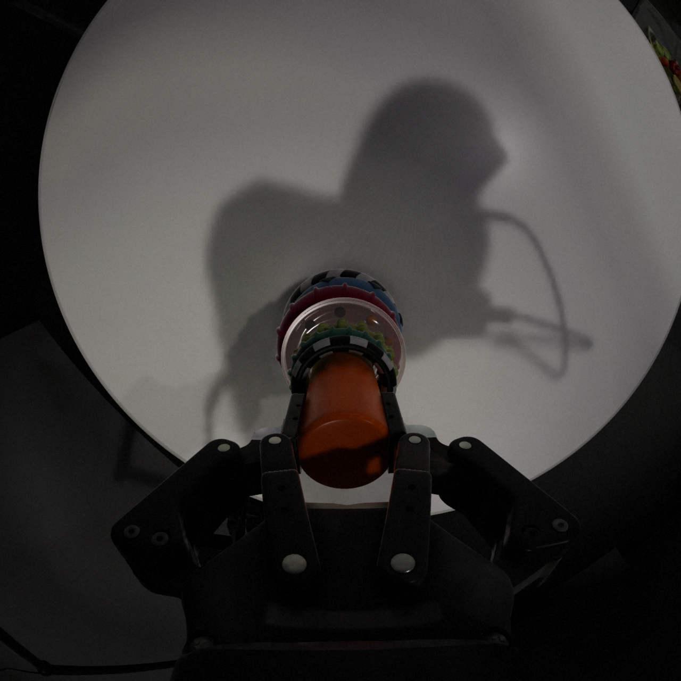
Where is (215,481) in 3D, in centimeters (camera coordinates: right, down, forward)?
(-4.9, 5.6, 11.8)

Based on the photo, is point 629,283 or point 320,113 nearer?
point 320,113

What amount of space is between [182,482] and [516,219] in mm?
346

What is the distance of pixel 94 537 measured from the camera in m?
1.041

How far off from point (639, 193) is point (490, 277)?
254mm

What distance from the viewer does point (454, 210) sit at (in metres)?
0.291

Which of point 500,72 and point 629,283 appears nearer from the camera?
point 500,72

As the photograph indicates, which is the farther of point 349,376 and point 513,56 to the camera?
point 513,56

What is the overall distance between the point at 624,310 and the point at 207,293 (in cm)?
50.3

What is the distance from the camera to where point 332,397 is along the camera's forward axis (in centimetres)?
13.8

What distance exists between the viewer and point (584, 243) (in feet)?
0.972

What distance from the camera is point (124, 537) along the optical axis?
0.228 ft

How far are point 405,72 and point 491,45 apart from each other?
0.107m

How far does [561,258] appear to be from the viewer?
30.3 cm

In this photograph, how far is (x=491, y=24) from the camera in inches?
8.40

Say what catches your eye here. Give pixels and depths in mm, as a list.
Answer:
- orange stand (340, 427): 125 mm

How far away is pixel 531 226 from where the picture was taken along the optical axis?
0.293 metres

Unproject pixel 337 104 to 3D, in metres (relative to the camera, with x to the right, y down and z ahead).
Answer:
(-0.003, -0.218, 0.255)
